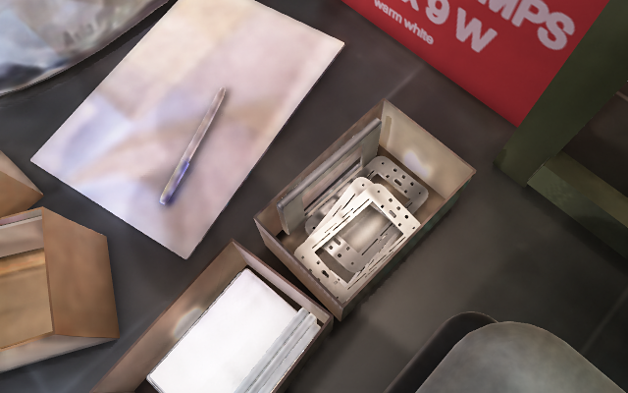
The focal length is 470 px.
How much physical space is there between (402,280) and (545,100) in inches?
7.65

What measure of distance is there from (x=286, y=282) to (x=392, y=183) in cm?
16.3

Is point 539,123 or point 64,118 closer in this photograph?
point 539,123

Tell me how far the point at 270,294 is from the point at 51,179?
0.876 ft

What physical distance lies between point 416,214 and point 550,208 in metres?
0.13

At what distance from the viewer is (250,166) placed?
0.48 meters

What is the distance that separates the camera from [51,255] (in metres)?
0.35

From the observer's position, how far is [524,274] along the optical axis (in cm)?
43.3

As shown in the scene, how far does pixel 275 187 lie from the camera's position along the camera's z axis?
0.47 m

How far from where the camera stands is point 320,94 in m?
0.51

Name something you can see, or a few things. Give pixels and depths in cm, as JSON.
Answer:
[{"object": "cover plate", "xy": [297, 215], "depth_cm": 42.7}, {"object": "white plate", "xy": [280, 340], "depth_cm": 34.4}, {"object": "green stand", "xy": [559, 116], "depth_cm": 36.6}, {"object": "paper sheet", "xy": [95, 150], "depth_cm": 49.3}]

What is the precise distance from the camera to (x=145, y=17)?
1.798ft

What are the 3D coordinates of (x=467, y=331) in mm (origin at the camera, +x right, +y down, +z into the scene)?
(105, 92, 319)

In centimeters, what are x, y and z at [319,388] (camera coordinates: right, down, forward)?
(0.5, 16.5, 40.1)

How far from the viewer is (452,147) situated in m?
0.48

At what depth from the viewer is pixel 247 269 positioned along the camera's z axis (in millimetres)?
418

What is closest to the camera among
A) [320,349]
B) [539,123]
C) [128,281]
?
[539,123]

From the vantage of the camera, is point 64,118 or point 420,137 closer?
point 420,137
